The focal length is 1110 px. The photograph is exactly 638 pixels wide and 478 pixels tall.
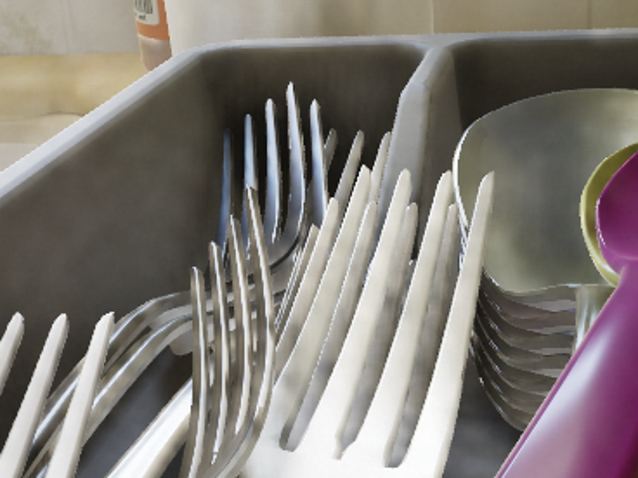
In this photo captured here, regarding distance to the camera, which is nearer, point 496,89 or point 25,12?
point 496,89

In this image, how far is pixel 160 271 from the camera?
218mm

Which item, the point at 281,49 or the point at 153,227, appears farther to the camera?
the point at 281,49

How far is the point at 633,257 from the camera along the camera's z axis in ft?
0.47

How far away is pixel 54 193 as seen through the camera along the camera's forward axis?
184 mm

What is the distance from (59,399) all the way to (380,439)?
46 millimetres

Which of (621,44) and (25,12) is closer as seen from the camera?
(621,44)

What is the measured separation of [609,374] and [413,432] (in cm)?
4.2

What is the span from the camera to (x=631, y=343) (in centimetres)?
11.7

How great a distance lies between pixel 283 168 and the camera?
0.26 meters

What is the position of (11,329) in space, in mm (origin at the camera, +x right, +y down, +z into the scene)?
(-42, 12, 149)

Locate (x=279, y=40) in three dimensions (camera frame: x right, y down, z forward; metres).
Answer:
(-0.009, -0.046, 0.258)

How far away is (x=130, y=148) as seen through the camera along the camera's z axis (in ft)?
0.70

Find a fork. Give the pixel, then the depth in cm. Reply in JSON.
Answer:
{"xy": [210, 461], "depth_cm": 14.9}

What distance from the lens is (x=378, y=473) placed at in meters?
0.14

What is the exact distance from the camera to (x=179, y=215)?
0.23m

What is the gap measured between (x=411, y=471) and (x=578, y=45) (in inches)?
5.06

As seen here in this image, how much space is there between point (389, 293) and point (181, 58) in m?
0.10
